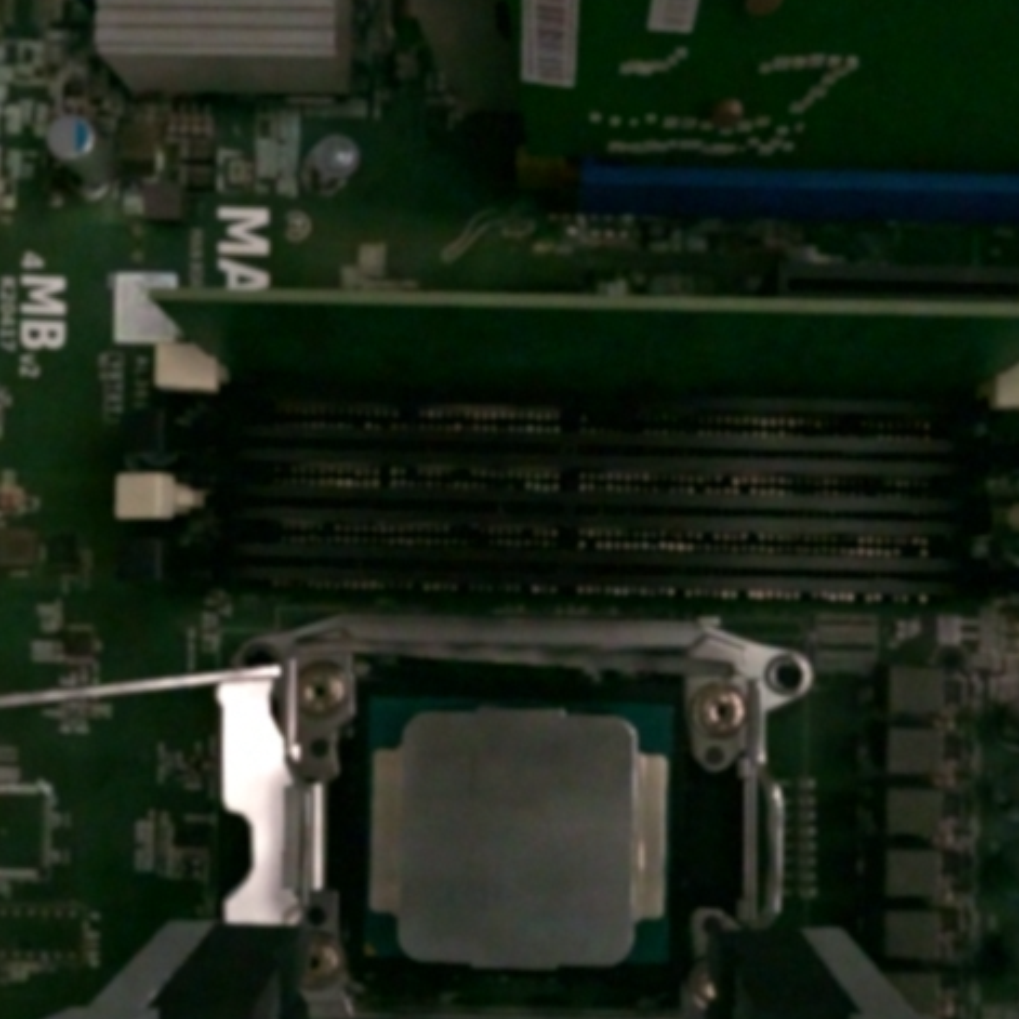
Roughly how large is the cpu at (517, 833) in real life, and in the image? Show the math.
Actual size ≈ 5.2 cm
Edge pixels: (368, 830), (668, 837)
Size in the image = √((668 − 368)² + (837 − 830)²) = 300 px
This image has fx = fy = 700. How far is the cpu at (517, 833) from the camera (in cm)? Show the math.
Depth = focal length × actual size ÷ size in the image = 700 × 5.2 ÷ 300 = 12.1 cm
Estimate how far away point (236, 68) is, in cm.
12.3
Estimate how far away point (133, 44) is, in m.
0.119
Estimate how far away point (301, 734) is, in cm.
12.4
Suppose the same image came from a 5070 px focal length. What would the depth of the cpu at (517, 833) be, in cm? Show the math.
Depth = focal length × actual size ÷ size in the image = 5070 × 5.2 ÷ 300 = 87.9 cm
